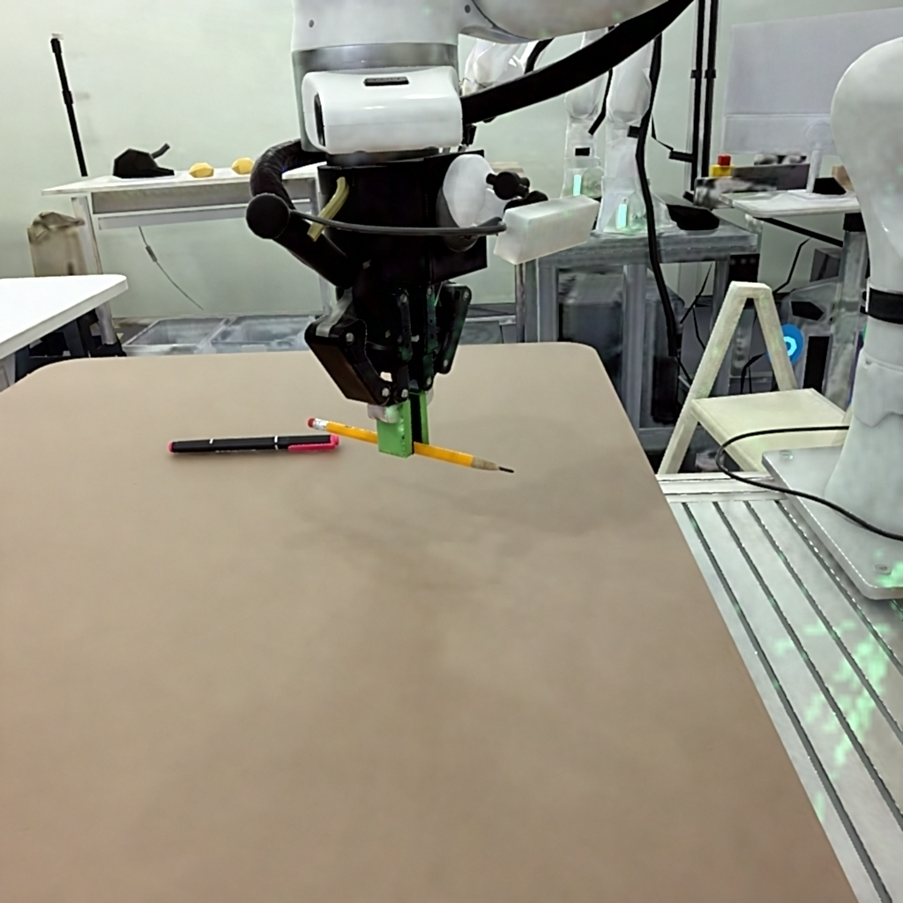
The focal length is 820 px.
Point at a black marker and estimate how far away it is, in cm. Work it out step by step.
Position in the image: (204, 444)
Edge pixels: (168, 447), (288, 442)
Size in pixels = √((288 - 168)² + (447 - 442)²) = 120 px
Real size ≈ 9.4 cm
Depth = focal length · real size / size in pixels = 820 · 9.4 / 120 = 64.2 cm
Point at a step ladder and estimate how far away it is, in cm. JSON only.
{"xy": [755, 412], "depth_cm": 114.9}
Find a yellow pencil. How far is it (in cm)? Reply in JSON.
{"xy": [459, 458], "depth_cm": 49.5}
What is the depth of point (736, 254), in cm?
222.3
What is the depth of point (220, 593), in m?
0.460
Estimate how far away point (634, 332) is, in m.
2.351
